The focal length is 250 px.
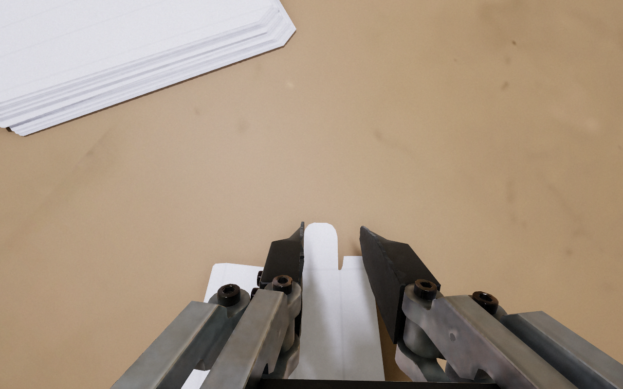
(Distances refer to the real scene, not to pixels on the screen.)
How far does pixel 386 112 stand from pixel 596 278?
17.4 cm

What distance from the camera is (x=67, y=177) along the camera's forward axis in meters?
0.154

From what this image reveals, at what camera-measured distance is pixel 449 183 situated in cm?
17.2

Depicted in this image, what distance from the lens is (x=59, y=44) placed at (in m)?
0.165

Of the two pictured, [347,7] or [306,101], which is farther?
[347,7]

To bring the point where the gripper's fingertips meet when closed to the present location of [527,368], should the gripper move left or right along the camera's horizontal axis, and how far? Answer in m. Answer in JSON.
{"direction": "right", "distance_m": 0.023}

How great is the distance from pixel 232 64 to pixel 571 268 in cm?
26.5

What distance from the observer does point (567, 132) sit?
0.187 m

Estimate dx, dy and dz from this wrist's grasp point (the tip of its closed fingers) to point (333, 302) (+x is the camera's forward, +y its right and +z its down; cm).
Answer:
(1.3, 0.2, 4.4)

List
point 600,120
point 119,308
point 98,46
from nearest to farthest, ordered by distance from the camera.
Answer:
1. point 119,308
2. point 98,46
3. point 600,120

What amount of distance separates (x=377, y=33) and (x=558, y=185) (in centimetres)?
17.0

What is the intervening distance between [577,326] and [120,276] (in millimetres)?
274

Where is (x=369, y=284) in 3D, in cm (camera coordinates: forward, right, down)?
(15.2, 3.4, 5.4)

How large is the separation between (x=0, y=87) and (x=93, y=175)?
78 millimetres

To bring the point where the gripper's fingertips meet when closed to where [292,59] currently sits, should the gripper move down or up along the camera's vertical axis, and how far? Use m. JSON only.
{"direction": "up", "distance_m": 0.117}

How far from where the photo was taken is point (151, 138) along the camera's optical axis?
16.4 centimetres

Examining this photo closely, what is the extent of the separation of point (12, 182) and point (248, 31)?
17.4 centimetres

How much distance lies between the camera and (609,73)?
203 mm

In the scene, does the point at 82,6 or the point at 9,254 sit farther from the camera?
the point at 82,6

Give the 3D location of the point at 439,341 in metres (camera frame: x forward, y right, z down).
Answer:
(0.057, 0.029, 0.033)

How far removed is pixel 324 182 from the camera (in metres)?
0.166

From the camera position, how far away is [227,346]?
0.041 meters

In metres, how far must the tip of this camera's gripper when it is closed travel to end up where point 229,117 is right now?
0.103

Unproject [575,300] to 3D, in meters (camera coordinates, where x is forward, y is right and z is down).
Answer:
(0.159, 0.166, 0.067)

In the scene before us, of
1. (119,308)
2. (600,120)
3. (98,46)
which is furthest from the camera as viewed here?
(600,120)

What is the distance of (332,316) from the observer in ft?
0.479

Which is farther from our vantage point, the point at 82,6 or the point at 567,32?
the point at 567,32
